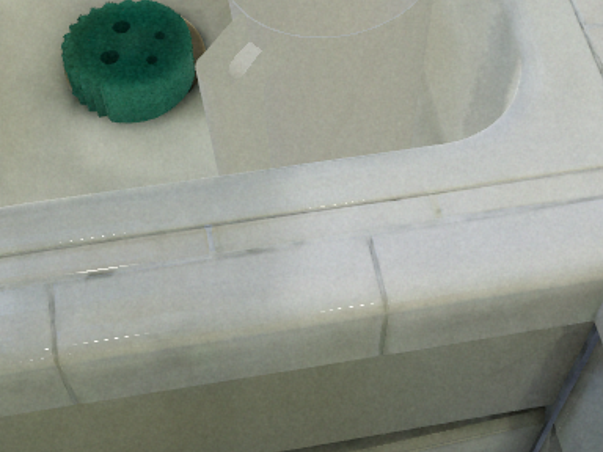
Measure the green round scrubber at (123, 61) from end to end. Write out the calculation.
Actual size ~ 9.8 cm
Opposite edges: (66, 71), (192, 50)
Size in pixels = sqrt((192 - 66)**2 + (71 - 50)**2) = 128 px
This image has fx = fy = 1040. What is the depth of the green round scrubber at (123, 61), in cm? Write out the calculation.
Distance = focal length * actual size / size in pixels = 1040 * 9.8 / 128 = 79.6 cm
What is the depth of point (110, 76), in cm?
77.6
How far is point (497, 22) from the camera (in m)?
0.62
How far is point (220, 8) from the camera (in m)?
0.86
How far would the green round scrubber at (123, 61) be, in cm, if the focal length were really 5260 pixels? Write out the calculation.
Distance = focal length * actual size / size in pixels = 5260 * 9.8 / 128 = 402.7 cm
